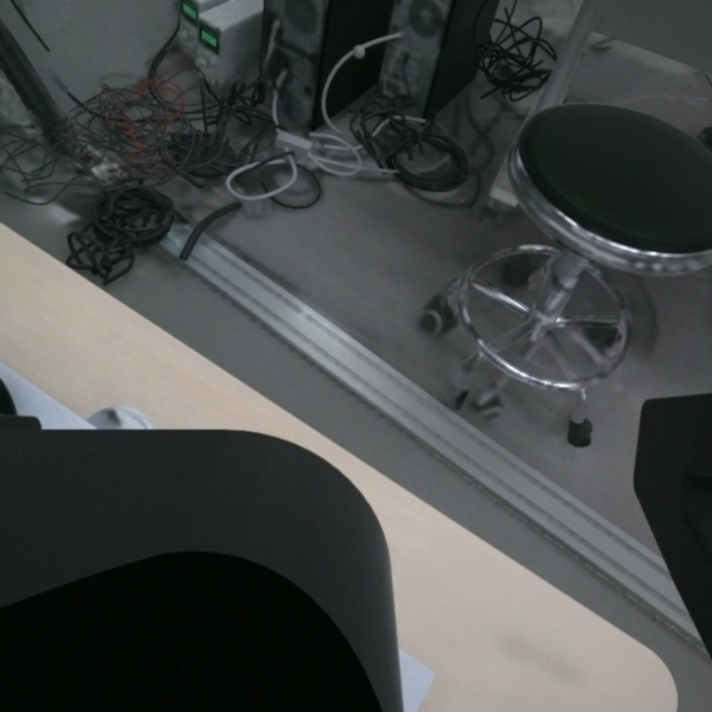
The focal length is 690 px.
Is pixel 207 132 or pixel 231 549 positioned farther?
pixel 207 132

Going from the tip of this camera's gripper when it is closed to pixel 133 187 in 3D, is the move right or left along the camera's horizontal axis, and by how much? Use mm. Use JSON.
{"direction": "left", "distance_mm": 417}

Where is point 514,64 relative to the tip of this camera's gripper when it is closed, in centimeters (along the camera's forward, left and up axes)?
(175.4, -42.7, 79.7)

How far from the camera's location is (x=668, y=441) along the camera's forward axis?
0.304ft

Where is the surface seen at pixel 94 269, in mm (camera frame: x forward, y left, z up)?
(1209, 458, 151)

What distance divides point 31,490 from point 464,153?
1.60 meters

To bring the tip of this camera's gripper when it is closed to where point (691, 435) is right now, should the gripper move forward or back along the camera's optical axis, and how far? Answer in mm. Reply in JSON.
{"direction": "back", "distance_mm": 18}

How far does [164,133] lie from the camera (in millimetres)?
1424

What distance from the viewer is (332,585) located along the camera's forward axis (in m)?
0.02

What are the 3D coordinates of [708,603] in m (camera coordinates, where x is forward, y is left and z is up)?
(0.083, -0.042, -0.030)

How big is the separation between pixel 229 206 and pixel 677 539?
131.8cm

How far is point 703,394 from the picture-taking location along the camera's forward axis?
0.08 metres

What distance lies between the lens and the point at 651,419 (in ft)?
0.32

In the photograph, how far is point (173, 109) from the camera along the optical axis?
153.4cm

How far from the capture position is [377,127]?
156.4 cm

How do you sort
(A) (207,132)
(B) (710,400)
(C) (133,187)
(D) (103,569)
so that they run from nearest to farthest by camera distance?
1. (D) (103,569)
2. (B) (710,400)
3. (C) (133,187)
4. (A) (207,132)

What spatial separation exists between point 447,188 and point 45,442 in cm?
151.3

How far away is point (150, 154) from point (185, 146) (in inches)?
2.86

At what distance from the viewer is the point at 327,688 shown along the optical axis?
0.03 m

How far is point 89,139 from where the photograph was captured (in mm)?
1432

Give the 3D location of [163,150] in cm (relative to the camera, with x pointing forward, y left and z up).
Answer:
(140.9, 39.1, 41.8)

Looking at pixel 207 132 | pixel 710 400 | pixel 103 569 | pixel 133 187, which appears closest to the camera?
pixel 103 569

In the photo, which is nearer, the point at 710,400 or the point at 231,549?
the point at 231,549

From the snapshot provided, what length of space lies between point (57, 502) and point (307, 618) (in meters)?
0.01

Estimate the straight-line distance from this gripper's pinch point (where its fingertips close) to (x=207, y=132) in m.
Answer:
1.50

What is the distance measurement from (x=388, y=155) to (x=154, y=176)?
48.2cm

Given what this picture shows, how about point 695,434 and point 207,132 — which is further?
point 207,132
